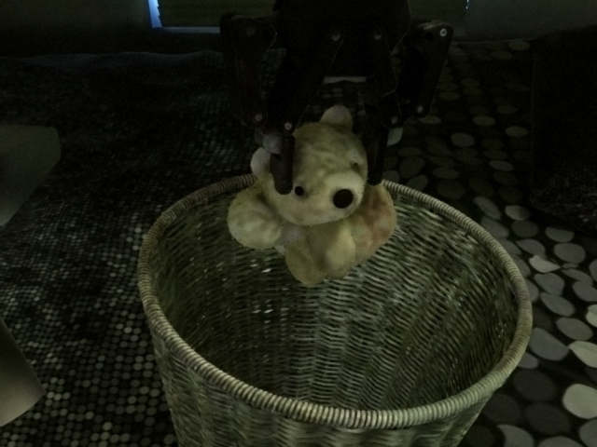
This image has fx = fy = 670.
distance from camera to the cream plush bear at (324, 188): 396 millimetres
the wicker basket at (209, 396) depth estimate: 402 millimetres
3D dist the wicker basket at (209, 396) to the cream plush bear at (324, 188): 143 millimetres
pixel (451, 165) vs pixel (215, 378) closest: pixel (215, 378)
